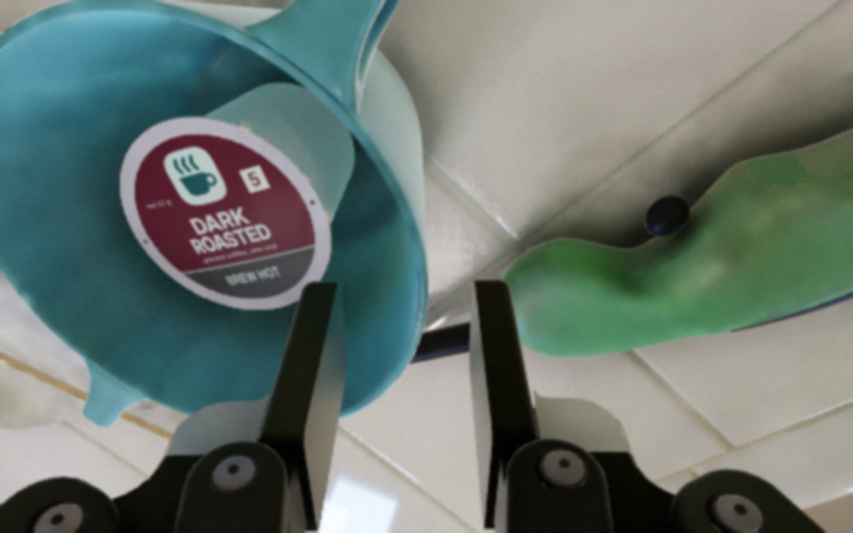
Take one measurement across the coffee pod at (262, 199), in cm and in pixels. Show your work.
Physical size ≈ 5.4 cm
Endpoints: (140, 244), (353, 166)
Apparent size = √((353 − 140)² + (244 − 166)²) = 227 px
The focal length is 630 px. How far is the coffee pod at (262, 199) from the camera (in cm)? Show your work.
Depth = focal length × physical size ÷ apparent size = 630 × 5.4 ÷ 227 = 15.0 cm
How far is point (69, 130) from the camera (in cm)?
14.2
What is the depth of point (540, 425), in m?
0.087
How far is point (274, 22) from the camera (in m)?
0.095
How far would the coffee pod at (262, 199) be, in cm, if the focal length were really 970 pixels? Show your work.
Depth = focal length × physical size ÷ apparent size = 970 × 5.4 ÷ 227 = 23.1 cm
